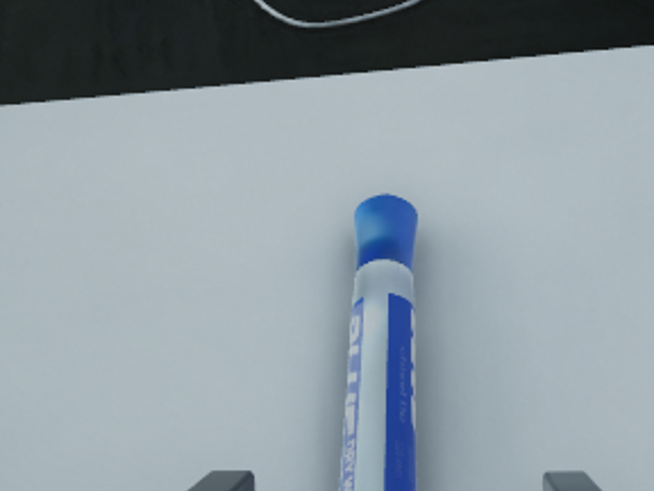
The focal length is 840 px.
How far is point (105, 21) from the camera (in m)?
1.438
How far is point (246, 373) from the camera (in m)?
0.224
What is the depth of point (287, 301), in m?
0.240
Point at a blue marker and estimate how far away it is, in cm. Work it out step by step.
Position in the image: (375, 328)
Edge pixels: (342, 444), (414, 444)
Size in pixels = 414 - 342 = 72 px
Real size ≈ 1.7 cm
Distance = focal length × real size / size in pixels = 840 × 1.7 / 72 = 19.8 cm
